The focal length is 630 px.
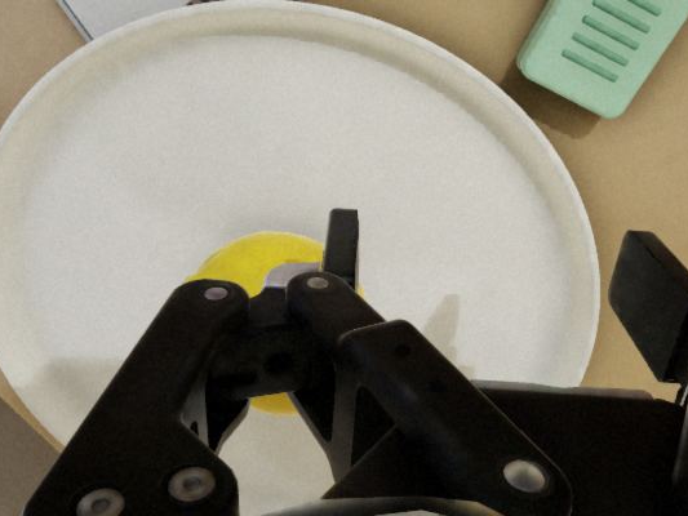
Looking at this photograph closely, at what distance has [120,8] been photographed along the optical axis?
0.854 feet

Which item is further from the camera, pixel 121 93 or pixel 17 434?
pixel 17 434

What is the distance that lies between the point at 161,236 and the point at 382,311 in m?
0.100

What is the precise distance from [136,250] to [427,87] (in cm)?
14.0

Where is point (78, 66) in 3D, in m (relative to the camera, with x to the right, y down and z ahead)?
(-0.093, -0.067, 0.223)

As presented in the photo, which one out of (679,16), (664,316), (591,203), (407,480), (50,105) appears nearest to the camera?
(407,480)

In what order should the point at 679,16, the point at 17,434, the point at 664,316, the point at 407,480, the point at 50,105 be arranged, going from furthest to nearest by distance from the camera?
the point at 17,434, the point at 50,105, the point at 679,16, the point at 664,316, the point at 407,480

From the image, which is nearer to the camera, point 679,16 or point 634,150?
point 679,16

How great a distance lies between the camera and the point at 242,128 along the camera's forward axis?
243mm

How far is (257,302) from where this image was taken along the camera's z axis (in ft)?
0.400

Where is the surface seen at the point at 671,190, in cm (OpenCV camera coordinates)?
(13.3, -2.8, 25.1)

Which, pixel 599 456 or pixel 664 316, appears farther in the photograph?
pixel 664 316

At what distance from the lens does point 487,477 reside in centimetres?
7.3

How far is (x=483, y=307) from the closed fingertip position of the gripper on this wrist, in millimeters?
110

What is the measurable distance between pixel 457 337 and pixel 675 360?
0.501 feet

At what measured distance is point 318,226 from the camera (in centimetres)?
26.1

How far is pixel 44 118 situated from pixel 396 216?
0.140 meters

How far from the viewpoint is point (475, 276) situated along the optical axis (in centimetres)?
26.8

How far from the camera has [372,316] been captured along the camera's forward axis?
10.9 cm

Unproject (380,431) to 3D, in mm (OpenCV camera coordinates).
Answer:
(6, 29, 105)

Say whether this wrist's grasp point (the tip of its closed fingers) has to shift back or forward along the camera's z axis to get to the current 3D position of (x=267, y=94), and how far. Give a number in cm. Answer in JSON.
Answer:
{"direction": "forward", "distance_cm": 6.5}

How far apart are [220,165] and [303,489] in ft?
0.601

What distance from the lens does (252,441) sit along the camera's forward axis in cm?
32.1

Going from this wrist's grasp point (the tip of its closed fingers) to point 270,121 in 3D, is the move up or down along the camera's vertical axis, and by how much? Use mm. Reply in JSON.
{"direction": "up", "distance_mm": 47}

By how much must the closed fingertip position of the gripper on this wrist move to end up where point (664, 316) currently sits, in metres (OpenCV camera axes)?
(0.033, 0.018, -0.034)

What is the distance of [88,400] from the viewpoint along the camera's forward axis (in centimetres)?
31.3

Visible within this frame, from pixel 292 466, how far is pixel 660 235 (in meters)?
0.210
